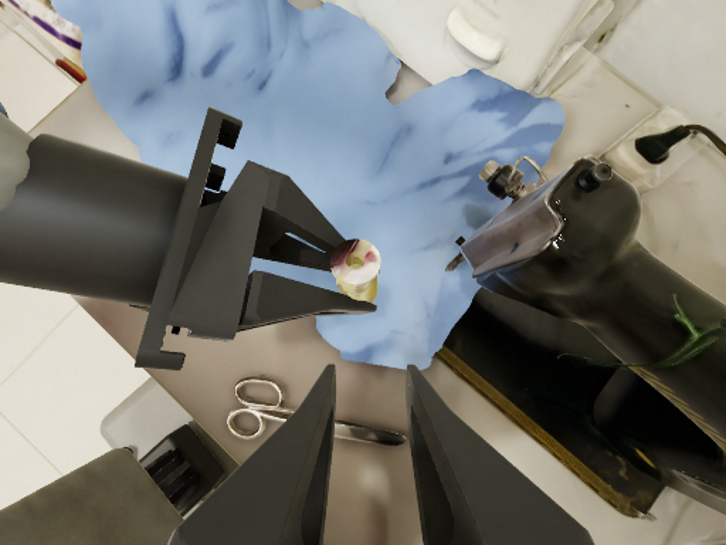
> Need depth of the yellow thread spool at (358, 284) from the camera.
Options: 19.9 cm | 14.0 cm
14.0 cm
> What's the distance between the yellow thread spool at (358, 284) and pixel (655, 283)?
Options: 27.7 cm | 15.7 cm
15.7 cm
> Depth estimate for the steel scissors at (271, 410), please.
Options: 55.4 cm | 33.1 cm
33.1 cm
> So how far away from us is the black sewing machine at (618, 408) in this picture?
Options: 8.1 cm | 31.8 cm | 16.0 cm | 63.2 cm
31.8 cm
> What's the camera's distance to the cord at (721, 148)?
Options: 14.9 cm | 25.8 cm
25.8 cm
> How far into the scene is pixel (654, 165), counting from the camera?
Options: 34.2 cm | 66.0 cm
34.2 cm
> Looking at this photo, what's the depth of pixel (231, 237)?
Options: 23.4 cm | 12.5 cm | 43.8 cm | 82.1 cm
12.5 cm
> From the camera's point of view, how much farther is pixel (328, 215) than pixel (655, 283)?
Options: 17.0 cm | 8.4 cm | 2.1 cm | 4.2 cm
17.0 cm
